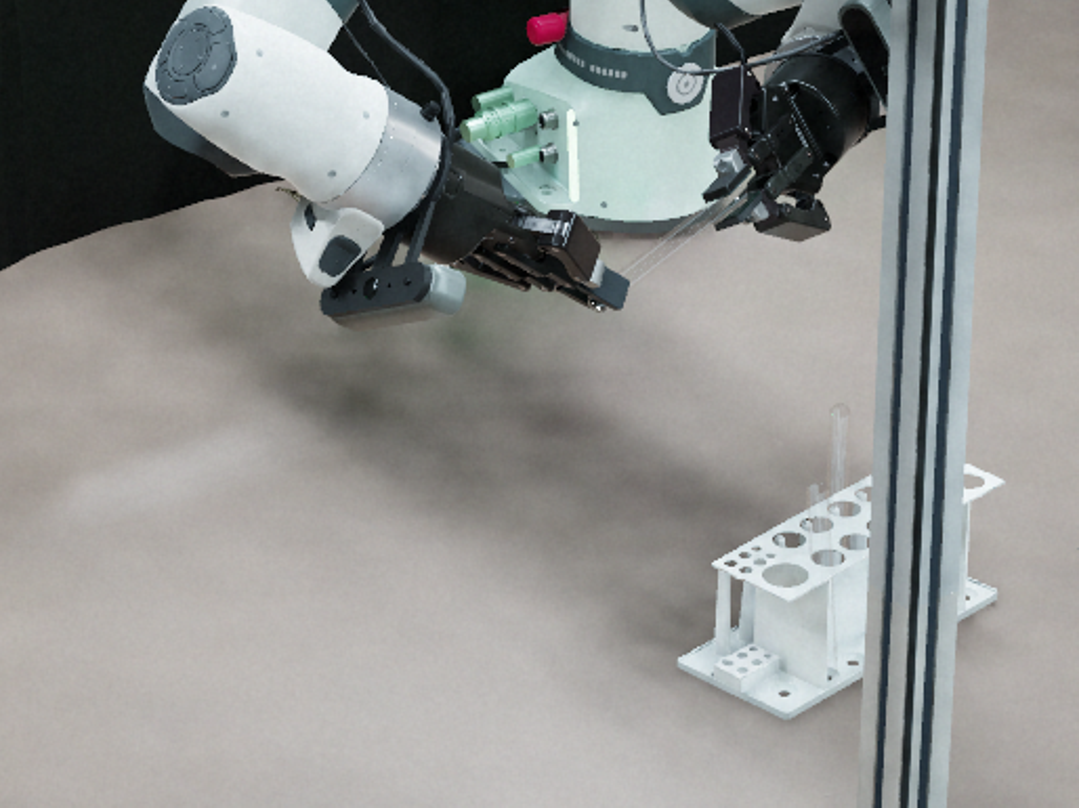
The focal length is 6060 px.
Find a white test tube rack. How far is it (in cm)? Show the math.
Location: (790, 641)
Edge pixels: (755, 538), (841, 690)
Apparent size = √((841 − 755)² + (690 − 538)²) = 175 px
Real size ≈ 12.0 cm
Depth = focal length × real size / apparent size = 6060 × 12.0 / 175 = 415.5 cm
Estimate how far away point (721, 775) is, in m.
4.06
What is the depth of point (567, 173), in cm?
474.6
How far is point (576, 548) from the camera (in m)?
4.32
